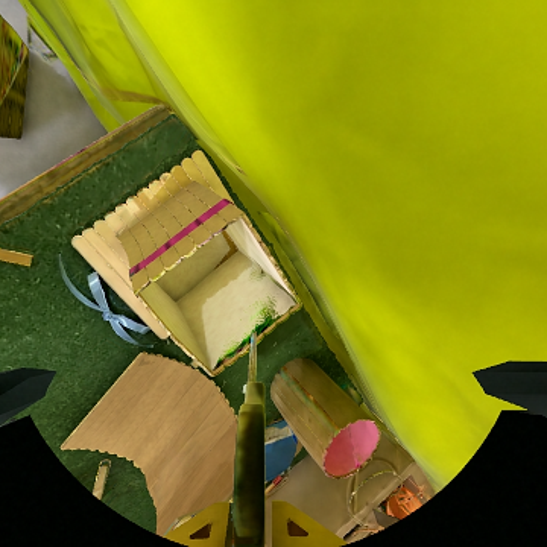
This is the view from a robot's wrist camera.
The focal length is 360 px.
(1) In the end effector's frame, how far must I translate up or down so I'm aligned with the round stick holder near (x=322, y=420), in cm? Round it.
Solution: Down by 15 centimetres.
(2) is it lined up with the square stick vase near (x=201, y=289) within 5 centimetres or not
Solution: Nope.
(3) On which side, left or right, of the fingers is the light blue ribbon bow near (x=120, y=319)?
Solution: Left.
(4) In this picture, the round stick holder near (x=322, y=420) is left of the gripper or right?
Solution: Right.
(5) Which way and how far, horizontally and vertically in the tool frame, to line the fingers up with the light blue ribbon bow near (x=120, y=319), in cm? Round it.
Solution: Left by 12 centimetres and down by 6 centimetres.
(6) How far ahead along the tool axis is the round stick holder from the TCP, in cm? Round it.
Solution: 19 centimetres.
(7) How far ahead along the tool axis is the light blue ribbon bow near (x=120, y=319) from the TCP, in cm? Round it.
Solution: 21 centimetres.
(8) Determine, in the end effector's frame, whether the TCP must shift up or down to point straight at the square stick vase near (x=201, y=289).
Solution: Down.
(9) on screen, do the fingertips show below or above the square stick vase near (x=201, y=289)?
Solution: Below.
